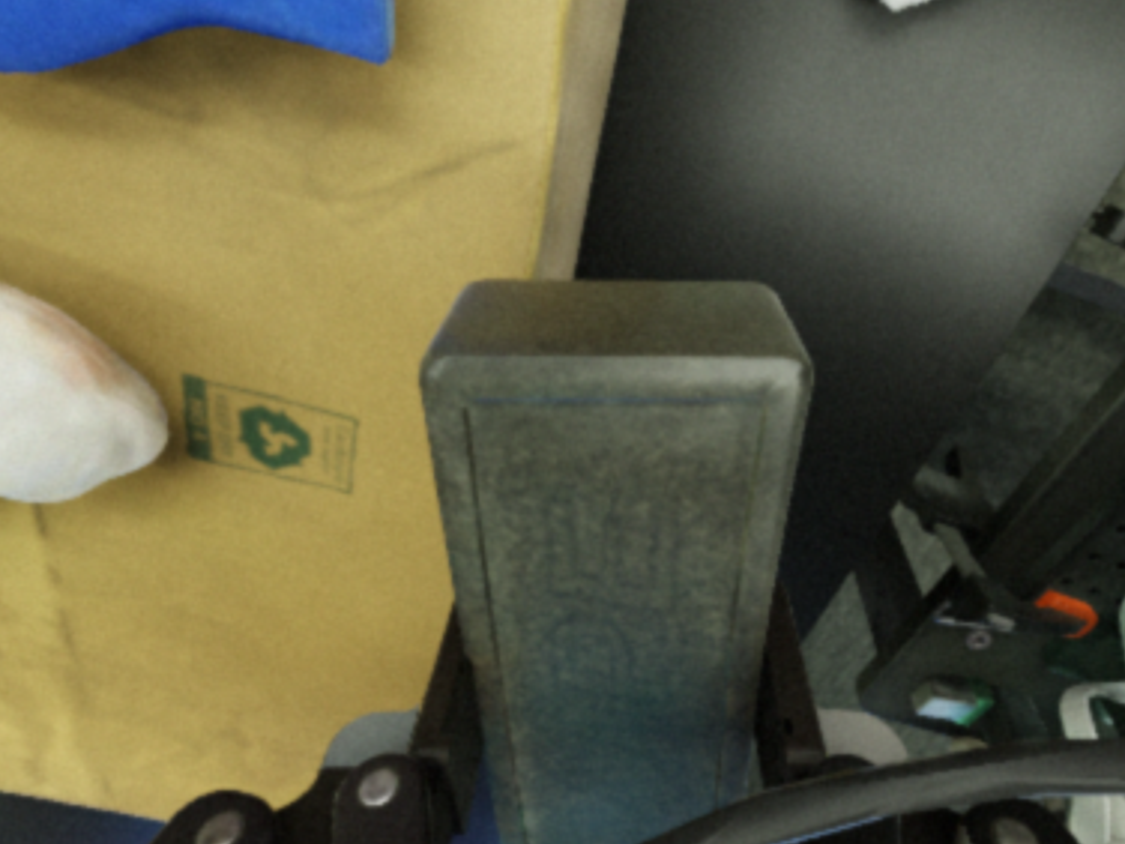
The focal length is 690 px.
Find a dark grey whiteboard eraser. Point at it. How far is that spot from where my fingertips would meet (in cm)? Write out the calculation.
Where the fingertips would meet: at (619, 606), depth: about 13.8 cm
Dark grey whiteboard eraser: at (572, 417), depth: about 8.9 cm
Ahead = object depth - fingertip depth = 8.9 - 13.8 = -4.9 cm
Right of the fingertips: about -0.5 cm
Down from the fingertips: about -3.6 cm
Straight-line distance = sqrt(ahead^2 + right^2 + down^2) = sqrt((-4.9)^2 + (-0.5)^2 + (-3.6)^2) = 6.1 cm
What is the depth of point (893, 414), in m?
0.498
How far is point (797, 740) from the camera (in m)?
0.100
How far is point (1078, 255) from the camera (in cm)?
116.2
